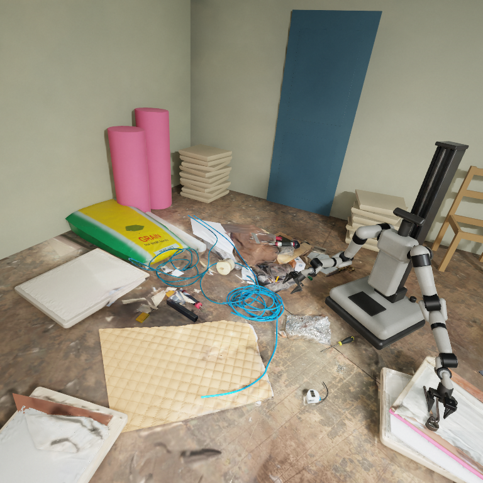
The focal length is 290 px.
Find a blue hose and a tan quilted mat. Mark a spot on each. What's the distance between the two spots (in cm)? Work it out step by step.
Blue hose: pixel (248, 317), depth ≈ 197.2 cm
Tan quilted mat: pixel (208, 351), depth ≈ 173.9 cm
Gap in the image plane ≈ 27.9 cm
Depth gap = 197.2 − 173.9 = 23.3 cm
Total distance = √(gap in the image plane² + depth gap²) = √(27.9² + 23.3²) = 36.3 cm
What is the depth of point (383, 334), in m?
1.76
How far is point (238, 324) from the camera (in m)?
1.95
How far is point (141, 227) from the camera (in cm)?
268.9
